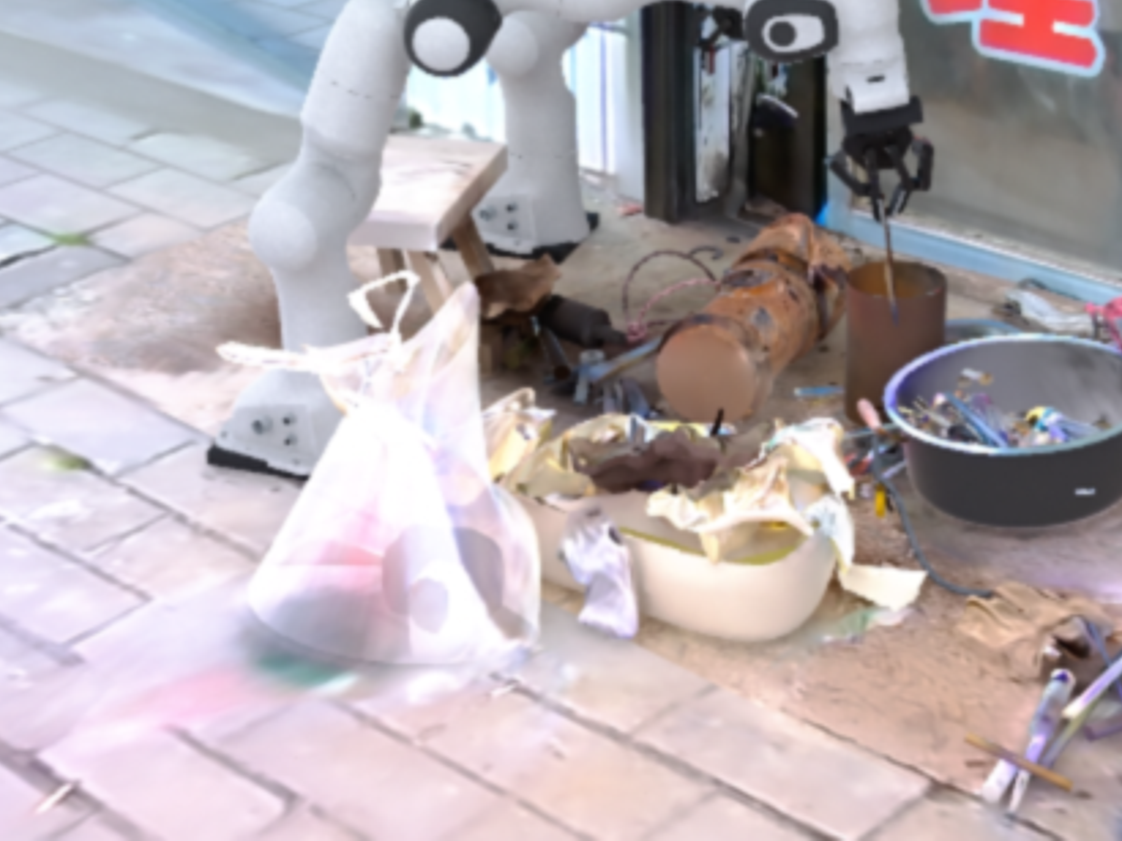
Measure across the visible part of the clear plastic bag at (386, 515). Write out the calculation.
True size ~ 42.3 cm
Edges: (357, 291), (405, 662)
Size in pixels = sqrt((405 - 357)**2 + (662 - 291)**2) = 374 px
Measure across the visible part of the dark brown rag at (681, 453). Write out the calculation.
True size ~ 21.7 cm
Edges: (581, 473), (767, 436)
Size in pixels = sqrt((767 - 581)**2 + (473 - 436)**2) = 190 px
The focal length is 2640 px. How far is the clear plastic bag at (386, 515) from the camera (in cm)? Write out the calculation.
Distance from the camera = focal length * true size / size in pixels = 2640 * 42.3 / 374 = 298.6 cm
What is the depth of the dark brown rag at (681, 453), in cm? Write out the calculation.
Distance from the camera = focal length * true size / size in pixels = 2640 * 21.7 / 190 = 301.5 cm
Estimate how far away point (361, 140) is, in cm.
323.8
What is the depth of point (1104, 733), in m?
2.736
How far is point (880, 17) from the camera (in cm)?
305.2
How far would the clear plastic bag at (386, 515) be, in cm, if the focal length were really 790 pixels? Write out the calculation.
Distance from the camera = focal length * true size / size in pixels = 790 * 42.3 / 374 = 89.4 cm
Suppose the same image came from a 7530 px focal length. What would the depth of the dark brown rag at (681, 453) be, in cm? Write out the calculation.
Distance from the camera = focal length * true size / size in pixels = 7530 * 21.7 / 190 = 860.0 cm
